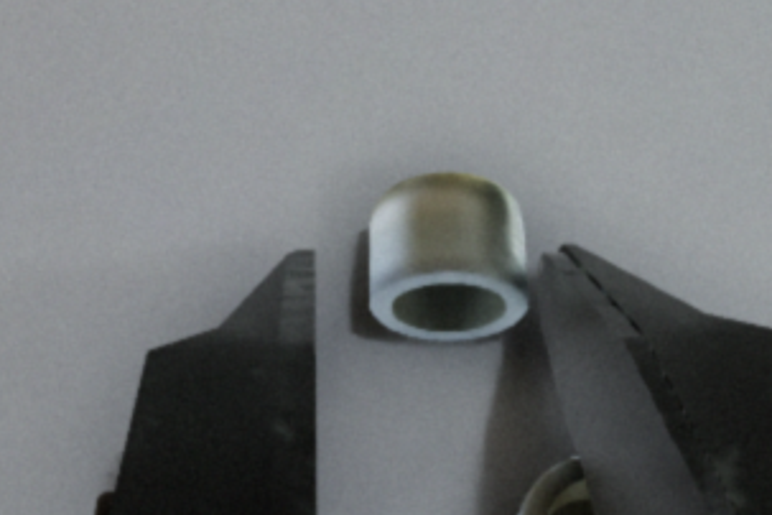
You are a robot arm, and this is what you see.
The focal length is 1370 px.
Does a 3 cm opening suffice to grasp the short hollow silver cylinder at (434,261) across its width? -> Yes.
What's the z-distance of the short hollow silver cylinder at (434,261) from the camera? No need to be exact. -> About 12 cm.
